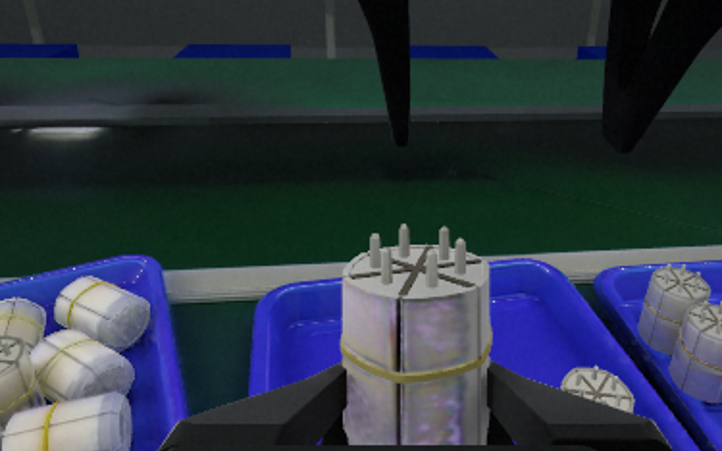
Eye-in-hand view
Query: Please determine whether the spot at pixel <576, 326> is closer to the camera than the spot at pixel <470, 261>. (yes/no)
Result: No.
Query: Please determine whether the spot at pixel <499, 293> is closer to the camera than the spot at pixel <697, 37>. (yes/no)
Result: No.
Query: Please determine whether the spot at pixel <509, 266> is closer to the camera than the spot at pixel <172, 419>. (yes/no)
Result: No.
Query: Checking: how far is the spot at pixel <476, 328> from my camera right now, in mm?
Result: 134
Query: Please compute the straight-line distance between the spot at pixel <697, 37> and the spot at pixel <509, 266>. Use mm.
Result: 374
